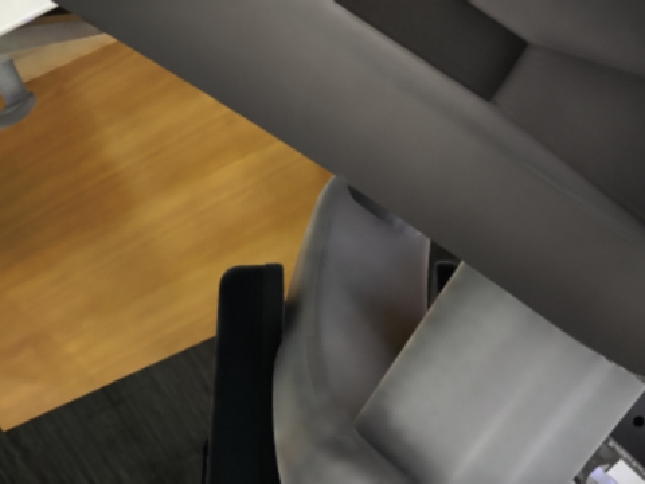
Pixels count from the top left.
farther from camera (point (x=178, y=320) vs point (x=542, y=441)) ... point (x=178, y=320)
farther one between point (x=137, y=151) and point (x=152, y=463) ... point (x=152, y=463)
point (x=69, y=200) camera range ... 93.3 centimetres
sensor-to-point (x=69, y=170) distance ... 92.5 centimetres
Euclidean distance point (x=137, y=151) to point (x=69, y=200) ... 8.2 centimetres
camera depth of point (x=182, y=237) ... 93.9 centimetres
